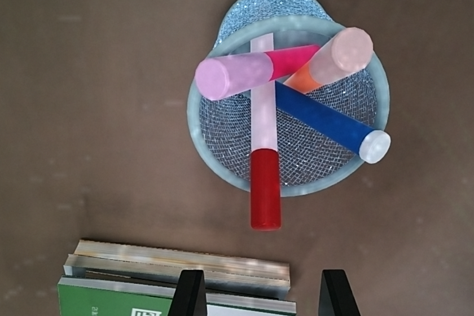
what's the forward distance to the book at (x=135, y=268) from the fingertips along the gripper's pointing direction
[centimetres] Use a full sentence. The fingertips would draw level with the book at (x=135, y=268) after a forward move of 17.8 centimetres.
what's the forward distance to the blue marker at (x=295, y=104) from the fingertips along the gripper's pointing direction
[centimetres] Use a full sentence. The fingertips would draw level with the blue marker at (x=295, y=104) after a forward move of 8.7 centimetres.
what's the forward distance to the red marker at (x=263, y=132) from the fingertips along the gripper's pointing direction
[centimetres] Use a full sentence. The fingertips would draw level with the red marker at (x=263, y=132) after a forward move of 7.5 centimetres.
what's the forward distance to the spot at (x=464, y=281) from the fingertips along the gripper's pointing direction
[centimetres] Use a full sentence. The fingertips would draw level with the spot at (x=464, y=281) after a forward move of 23.3 centimetres.
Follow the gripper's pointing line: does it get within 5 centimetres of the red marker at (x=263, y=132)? yes
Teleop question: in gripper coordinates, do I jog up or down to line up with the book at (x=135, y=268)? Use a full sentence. To aim directly at the book at (x=135, y=268), the end effector must shift, in its own frame, down.
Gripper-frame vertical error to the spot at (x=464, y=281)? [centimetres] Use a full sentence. For the arm to point straight at the spot at (x=464, y=281), its up/down shift in gripper coordinates is 21.2 centimetres down.
